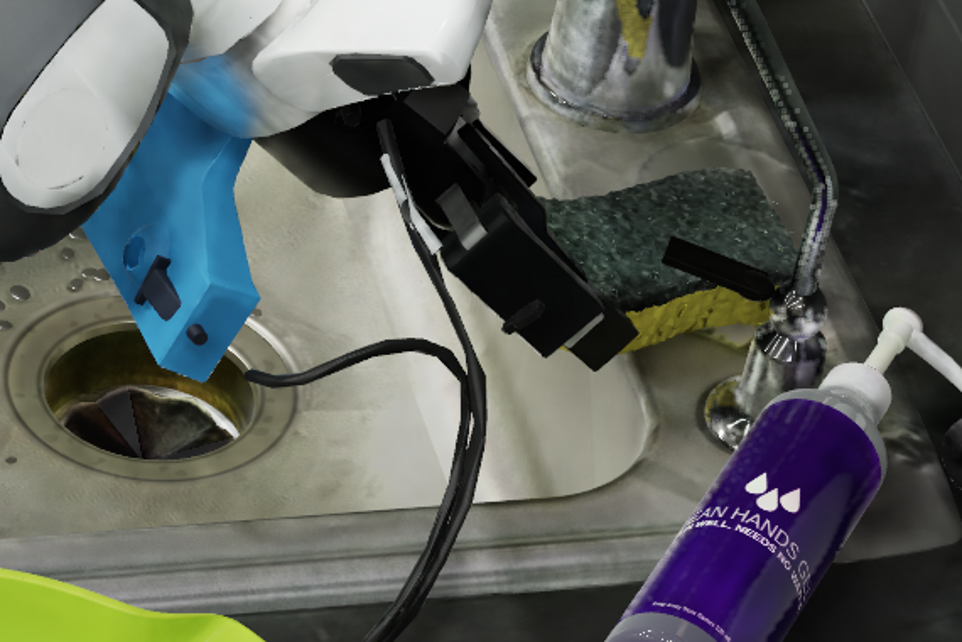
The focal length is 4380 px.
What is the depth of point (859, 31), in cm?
175.0
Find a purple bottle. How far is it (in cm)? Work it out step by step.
Location: (799, 509)
Endpoints: (702, 498), (821, 579)
Size in the image = √((821 - 702)² + (579 - 498)²) = 144 px
Actual size ≈ 4.7 cm
Depth = focal length · actual size / size in the image = 4380 · 4.7 / 144 = 143.0 cm
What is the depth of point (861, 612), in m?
1.471
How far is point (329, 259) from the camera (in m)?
1.800
